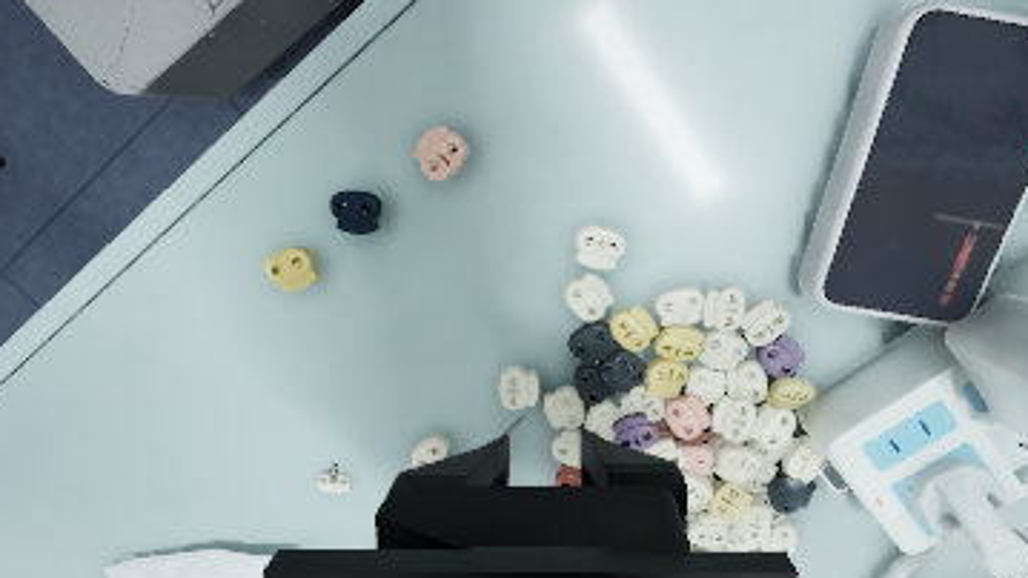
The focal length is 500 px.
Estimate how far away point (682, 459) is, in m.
0.218
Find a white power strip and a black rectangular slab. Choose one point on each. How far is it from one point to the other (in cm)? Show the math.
White power strip: pixel (877, 453), depth ≈ 19.6 cm
Black rectangular slab: pixel (871, 250), depth ≈ 18.1 cm
Difference in the image plane ≈ 7.9 cm
Depth difference = 19.6 − 18.1 = 1.5 cm
Distance = √(difference in the image plane² + depth difference²) = √(7.9² + 1.5²) = 8.0 cm
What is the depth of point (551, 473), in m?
0.237
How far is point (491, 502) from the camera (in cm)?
11.8
